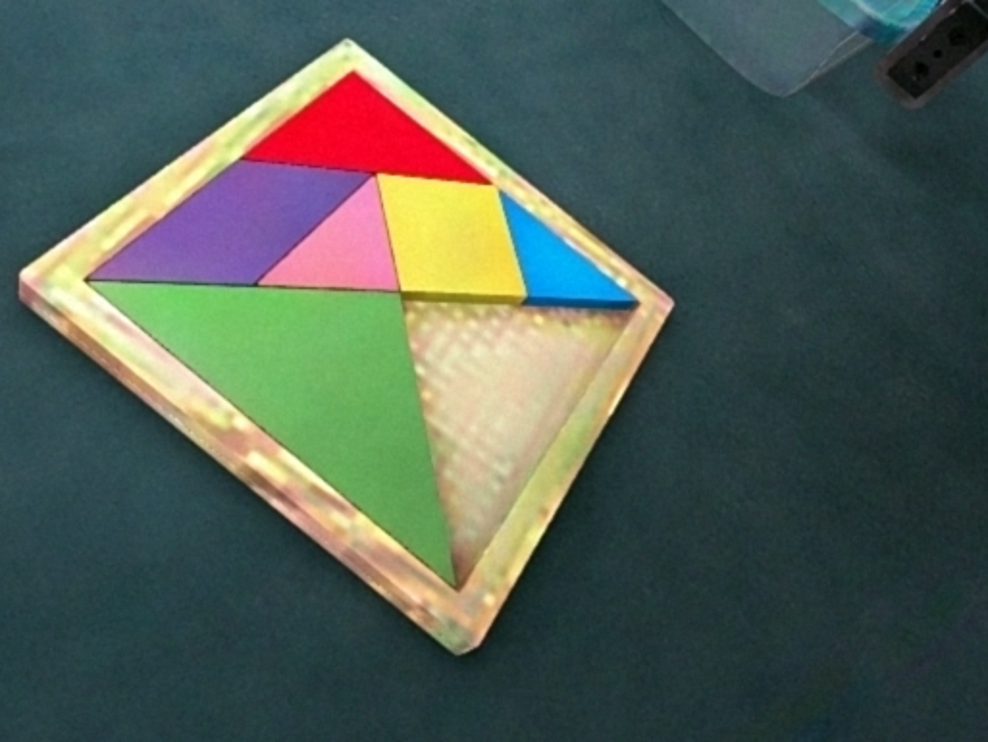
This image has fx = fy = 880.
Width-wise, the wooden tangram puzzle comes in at 11.8 centimetres.
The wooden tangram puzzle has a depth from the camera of 22.0 centimetres.
